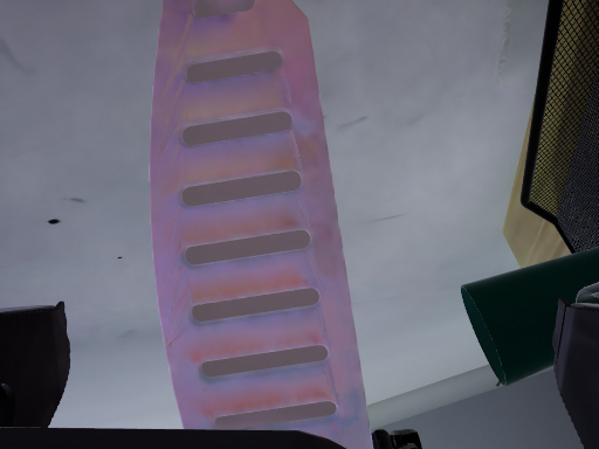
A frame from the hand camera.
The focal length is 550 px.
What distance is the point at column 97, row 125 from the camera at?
340 mm
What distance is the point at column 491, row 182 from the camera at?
585 mm
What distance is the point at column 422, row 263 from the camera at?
758 mm
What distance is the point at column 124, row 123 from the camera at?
345 mm
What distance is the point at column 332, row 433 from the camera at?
163 mm
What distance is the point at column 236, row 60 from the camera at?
162 mm
